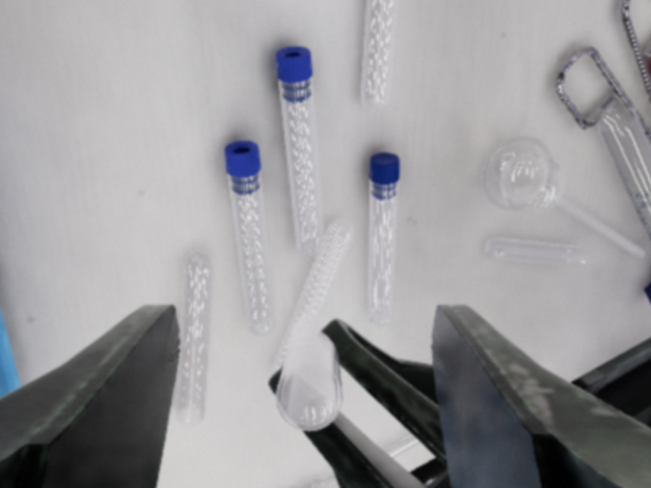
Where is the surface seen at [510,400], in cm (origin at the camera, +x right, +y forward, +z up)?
(2.3, 9.5, -1.9)

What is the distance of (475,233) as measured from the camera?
1.266ft

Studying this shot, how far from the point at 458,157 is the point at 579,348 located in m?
0.209

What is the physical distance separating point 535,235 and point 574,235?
3.4cm

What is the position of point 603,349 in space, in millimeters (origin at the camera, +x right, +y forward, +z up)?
(187, 519, -71)

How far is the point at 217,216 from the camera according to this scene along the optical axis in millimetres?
293

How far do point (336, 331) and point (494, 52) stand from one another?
0.207m

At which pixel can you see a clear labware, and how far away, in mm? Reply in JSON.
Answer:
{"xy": [305, 374], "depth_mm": 130}

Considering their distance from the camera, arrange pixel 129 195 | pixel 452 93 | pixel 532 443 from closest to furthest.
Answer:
1. pixel 532 443
2. pixel 129 195
3. pixel 452 93

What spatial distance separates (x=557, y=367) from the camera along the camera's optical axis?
495 mm

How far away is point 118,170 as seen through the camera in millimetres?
261

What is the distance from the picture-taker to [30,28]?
22.5 cm

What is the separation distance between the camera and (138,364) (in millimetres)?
119

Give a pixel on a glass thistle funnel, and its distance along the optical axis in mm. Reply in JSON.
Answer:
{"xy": [530, 178], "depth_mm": 379}

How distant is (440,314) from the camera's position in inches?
5.54

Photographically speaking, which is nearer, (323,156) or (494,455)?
(494,455)

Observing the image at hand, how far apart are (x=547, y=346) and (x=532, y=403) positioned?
1.314 ft

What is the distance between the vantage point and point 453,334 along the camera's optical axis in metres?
0.129

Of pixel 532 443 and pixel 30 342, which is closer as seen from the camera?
pixel 532 443
